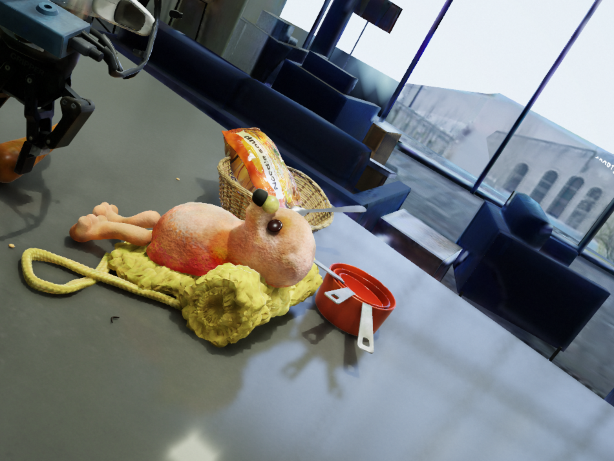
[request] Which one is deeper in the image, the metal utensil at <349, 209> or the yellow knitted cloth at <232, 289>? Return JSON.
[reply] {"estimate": "metal utensil"}
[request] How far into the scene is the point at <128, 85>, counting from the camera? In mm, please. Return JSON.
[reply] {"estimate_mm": 1165}
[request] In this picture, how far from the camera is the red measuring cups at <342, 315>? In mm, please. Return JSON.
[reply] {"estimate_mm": 701}
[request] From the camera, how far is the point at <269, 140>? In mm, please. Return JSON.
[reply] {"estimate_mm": 873}
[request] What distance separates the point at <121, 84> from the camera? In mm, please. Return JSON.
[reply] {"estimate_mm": 1145}
